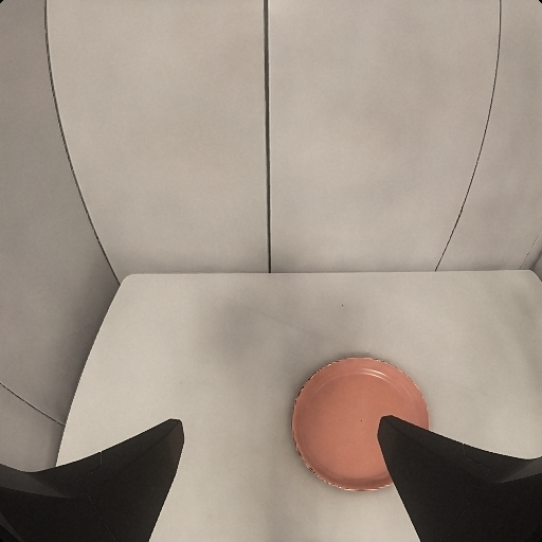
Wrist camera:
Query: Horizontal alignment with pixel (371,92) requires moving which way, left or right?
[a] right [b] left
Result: a
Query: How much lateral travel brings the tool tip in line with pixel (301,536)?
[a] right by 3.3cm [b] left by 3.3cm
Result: a
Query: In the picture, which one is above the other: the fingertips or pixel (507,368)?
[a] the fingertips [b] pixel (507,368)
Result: b
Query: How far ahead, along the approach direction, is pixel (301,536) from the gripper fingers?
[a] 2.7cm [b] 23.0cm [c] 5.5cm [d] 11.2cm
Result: d
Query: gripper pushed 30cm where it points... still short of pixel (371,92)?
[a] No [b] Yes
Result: a
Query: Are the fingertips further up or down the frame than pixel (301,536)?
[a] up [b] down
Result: a
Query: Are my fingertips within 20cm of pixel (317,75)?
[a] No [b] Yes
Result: a
